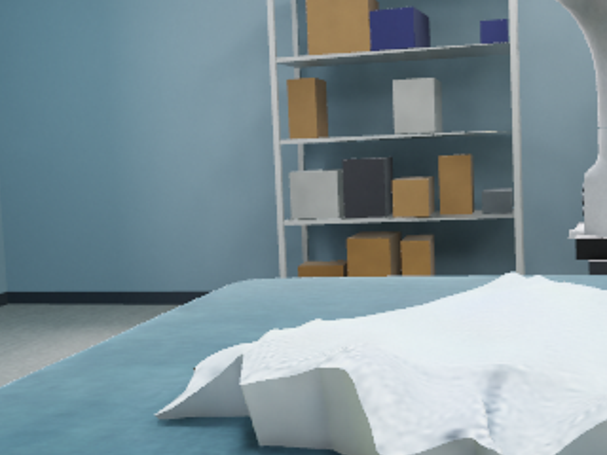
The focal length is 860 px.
depth to the white cloth at (564, 370): 38 centimeters.
depth to the spot at (570, 399): 37 centimeters.
depth to the spot at (272, 385): 41 centimeters.
depth to the spot at (439, 450): 34 centimeters.
depth to the spot at (165, 327): 74 centimeters.
depth to the spot at (456, 442): 34 centimeters.
camera-to-spot at (501, 404) distance: 36 centimeters.
